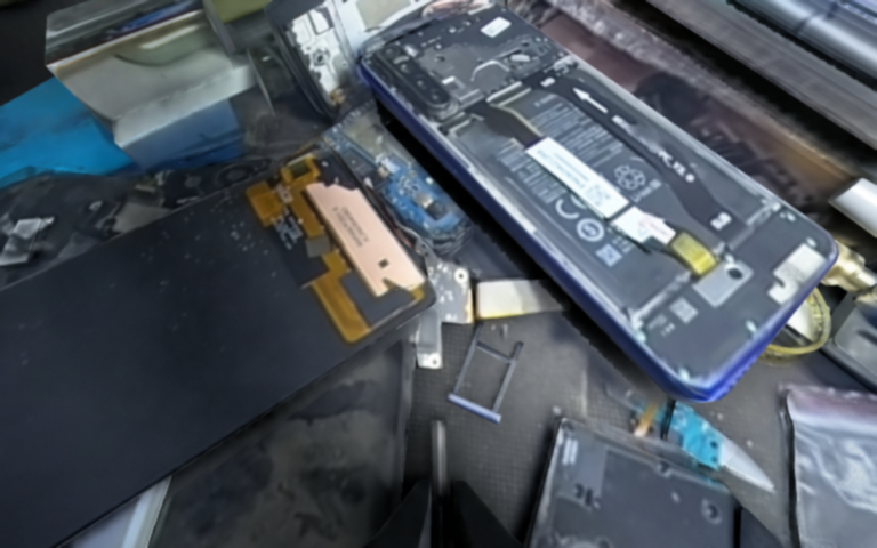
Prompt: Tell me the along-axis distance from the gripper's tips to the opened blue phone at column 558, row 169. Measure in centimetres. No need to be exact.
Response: approximately 3 cm

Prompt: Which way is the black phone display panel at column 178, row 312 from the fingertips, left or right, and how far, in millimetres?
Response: left: 72 mm

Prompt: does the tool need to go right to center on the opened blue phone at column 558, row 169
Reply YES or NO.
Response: YES

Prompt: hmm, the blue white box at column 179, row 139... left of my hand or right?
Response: left

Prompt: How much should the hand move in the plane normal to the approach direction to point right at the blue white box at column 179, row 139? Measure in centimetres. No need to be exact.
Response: left: 10 cm and up: 10 cm

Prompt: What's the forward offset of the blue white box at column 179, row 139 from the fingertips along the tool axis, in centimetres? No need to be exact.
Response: approximately 5 cm

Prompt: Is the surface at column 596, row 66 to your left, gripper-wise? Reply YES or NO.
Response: NO

